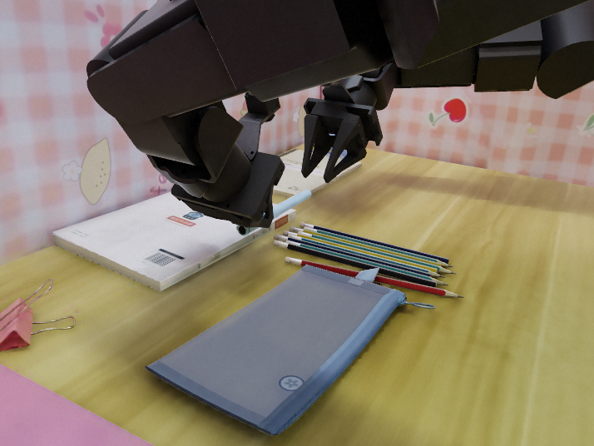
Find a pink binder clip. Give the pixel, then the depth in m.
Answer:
(14, 325), 0.375 m

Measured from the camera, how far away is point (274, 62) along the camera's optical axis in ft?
0.720

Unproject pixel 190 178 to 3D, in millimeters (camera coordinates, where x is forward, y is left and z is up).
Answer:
(412, 90, 38)

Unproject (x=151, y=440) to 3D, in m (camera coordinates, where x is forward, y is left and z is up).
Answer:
(0.300, 0.089, -0.134)

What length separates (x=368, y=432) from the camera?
1.034 feet

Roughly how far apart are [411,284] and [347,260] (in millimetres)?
77

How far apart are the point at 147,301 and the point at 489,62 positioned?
1.736 feet

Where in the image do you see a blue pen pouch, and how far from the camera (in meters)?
(306,330), 0.403 meters

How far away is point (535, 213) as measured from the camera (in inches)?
27.53

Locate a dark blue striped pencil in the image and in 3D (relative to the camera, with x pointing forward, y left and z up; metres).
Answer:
(442,260), at (0.546, -0.164, -0.042)

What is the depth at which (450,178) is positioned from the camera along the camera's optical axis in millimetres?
830

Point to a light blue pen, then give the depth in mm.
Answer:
(298, 197), 602 mm

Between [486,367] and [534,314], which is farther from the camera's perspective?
[534,314]

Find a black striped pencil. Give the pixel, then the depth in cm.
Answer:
(359, 265), 52.6 cm

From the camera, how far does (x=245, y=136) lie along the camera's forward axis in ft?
1.560

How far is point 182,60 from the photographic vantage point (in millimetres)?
267

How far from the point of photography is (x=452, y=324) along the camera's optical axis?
43.7 cm

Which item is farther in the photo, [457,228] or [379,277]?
[457,228]

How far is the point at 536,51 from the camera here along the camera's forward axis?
628 mm

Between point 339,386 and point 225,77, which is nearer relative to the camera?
point 225,77

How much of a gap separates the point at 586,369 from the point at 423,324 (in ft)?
0.431

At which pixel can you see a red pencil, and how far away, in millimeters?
(443, 293), 479 millimeters

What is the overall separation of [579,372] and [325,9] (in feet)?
1.154
